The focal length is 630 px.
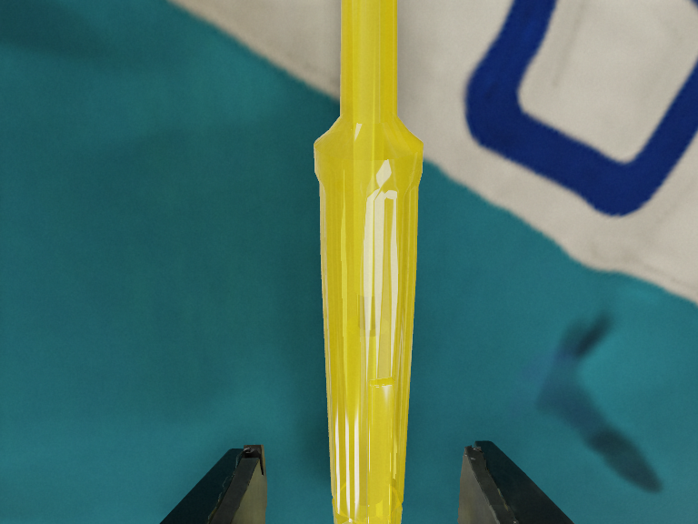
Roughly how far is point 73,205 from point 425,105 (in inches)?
2.02

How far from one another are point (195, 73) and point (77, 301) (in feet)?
0.123

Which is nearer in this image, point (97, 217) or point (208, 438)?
point (97, 217)

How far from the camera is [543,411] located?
0.125 metres

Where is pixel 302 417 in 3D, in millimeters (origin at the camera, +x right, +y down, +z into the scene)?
(-8, 28, 114)

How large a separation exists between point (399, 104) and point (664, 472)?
0.347 ft

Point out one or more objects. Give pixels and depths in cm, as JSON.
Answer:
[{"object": "yellow screwdriver", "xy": [376, 237], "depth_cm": 8.0}]

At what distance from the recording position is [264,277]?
0.098 m

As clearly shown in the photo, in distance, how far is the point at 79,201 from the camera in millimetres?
85

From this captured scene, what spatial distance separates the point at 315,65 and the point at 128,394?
0.059m

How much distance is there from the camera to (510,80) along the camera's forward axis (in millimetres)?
94

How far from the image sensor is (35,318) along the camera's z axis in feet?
0.300

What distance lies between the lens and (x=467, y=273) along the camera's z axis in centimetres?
10.8

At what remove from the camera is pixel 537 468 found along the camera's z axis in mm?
133

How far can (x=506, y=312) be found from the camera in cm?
11.3

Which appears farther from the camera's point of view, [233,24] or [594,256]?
[594,256]

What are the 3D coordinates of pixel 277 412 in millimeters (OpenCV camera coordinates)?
(-13, 27, 112)
